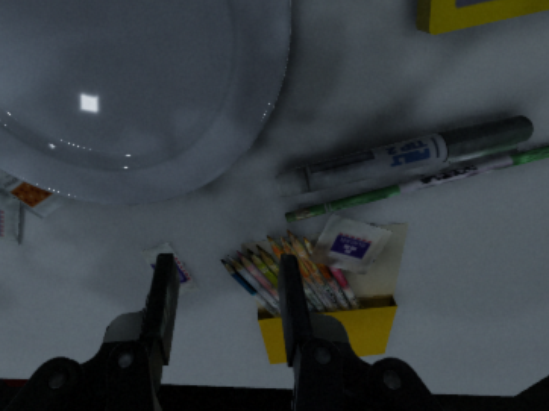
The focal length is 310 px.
Prompt: how far is the green pencil @ (472, 170) off the gripper centerline, left or right? Answer in a sentence.
Response: The left/right gap between the gripper fingers and the green pencil @ (472, 170) measures 14.7cm to the right.

Prompt: Looking at this frame, how far are the fingertips from the coloured pencil @ (299, 250)? Answer in a sentence.
Response: Right now, the coloured pencil @ (299, 250) is 10.3cm from the gripper tips.

Prompt: What is the projected distance from the fingertips to the green pencil @ (472, 170) along the approach direction? Answer in a sentence.
Response: The gripper's remaining advance to be level with the green pencil @ (472, 170) is 6.7cm.

